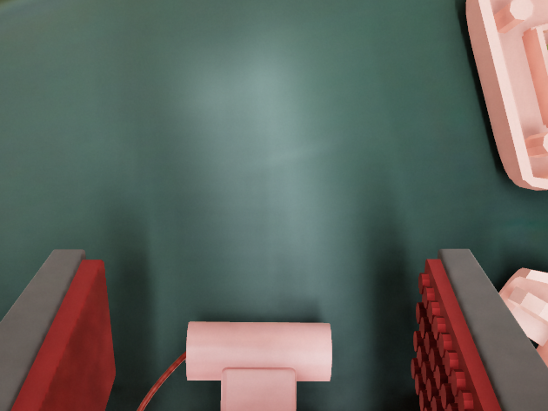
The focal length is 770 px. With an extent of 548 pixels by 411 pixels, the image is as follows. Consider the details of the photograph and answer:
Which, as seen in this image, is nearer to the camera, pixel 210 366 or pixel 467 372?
pixel 467 372

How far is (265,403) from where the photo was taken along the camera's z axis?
0.141m

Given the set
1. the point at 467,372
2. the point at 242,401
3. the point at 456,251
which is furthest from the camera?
the point at 242,401

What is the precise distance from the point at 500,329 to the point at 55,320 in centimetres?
5.6

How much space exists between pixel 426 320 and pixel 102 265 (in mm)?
48

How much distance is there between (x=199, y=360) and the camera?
0.465 ft

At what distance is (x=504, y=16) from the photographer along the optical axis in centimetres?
15.8

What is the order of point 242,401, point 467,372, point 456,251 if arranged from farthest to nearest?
point 242,401 > point 456,251 > point 467,372

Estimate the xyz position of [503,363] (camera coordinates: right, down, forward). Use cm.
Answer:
(2.7, 1.8, 8.9)

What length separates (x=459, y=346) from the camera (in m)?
0.093

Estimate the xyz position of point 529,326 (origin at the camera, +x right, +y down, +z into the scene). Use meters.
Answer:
(0.056, 0.027, 0.168)

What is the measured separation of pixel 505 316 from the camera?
0.098 metres

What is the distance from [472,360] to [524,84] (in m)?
0.095

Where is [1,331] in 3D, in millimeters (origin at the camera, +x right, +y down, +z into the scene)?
(-34, 16, 95)

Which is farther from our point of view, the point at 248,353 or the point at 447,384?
the point at 248,353

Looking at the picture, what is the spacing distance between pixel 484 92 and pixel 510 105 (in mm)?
12

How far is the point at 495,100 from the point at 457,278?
0.212 feet

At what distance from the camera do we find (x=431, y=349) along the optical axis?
0.105 m

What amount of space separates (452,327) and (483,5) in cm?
8.2

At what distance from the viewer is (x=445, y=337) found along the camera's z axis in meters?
0.098

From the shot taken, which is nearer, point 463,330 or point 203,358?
point 463,330

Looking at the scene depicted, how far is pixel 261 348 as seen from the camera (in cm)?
14.2

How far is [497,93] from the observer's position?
156 millimetres
